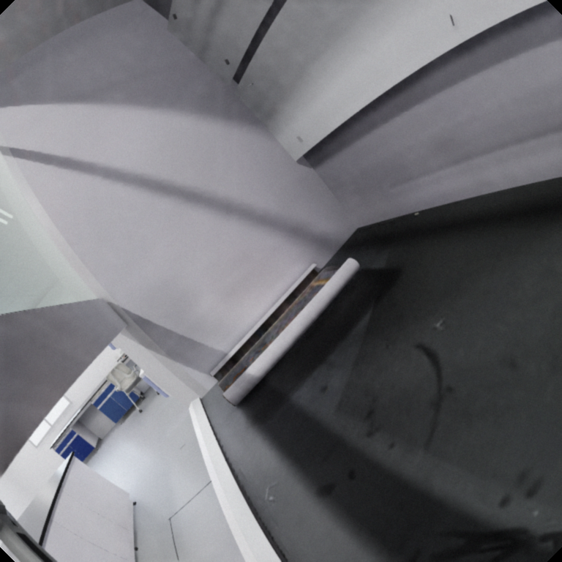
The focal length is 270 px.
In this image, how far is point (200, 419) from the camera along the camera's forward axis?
1.770ft

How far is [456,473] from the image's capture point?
6.26 inches

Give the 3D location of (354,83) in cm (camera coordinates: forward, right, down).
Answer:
(43.9, 15.4, -41.4)

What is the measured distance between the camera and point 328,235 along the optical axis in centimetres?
81.4

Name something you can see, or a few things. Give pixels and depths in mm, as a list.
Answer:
- curled sheet (301, 303): 651 mm

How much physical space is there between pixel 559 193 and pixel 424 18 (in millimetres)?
376

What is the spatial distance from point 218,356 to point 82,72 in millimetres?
976

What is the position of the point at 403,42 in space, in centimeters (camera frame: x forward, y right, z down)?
(30.1, 21.6, -42.0)

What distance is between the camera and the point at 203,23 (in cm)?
49.5

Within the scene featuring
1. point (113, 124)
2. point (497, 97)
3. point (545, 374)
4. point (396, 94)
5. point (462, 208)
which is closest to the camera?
point (545, 374)

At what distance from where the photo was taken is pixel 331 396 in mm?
361

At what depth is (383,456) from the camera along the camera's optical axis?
0.750 feet

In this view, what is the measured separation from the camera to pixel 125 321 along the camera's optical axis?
0.571 m

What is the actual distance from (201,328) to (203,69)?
0.805 metres

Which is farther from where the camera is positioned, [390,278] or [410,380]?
[390,278]

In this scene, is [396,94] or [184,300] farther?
[184,300]

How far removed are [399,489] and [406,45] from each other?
25.04 inches

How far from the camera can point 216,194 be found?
670mm
